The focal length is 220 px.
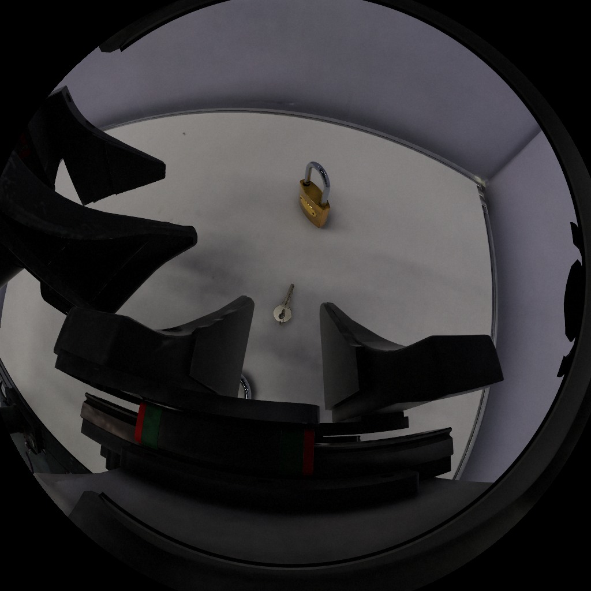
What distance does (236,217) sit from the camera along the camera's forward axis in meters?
0.25

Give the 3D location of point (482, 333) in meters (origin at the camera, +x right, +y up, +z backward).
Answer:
(0.275, -0.056, -0.236)

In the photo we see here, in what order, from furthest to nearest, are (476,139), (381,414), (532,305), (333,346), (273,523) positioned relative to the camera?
(476,139) → (532,305) → (333,346) → (381,414) → (273,523)

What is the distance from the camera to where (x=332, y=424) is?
0.07m

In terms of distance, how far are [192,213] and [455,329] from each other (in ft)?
1.25

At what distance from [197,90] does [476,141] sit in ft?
1.87

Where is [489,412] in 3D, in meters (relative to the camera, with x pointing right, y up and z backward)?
(0.323, -0.195, -0.225)

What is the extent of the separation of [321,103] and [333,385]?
45.2cm

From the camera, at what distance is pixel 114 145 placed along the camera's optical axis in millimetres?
86

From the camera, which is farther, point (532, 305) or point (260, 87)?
point (260, 87)

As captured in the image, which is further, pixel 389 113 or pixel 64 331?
pixel 389 113

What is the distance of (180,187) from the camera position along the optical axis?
0.26 metres

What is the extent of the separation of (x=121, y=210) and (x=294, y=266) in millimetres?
295

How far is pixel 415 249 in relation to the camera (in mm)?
255

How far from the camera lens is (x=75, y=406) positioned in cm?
18.8

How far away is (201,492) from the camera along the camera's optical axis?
0.065 ft

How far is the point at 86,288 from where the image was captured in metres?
0.07
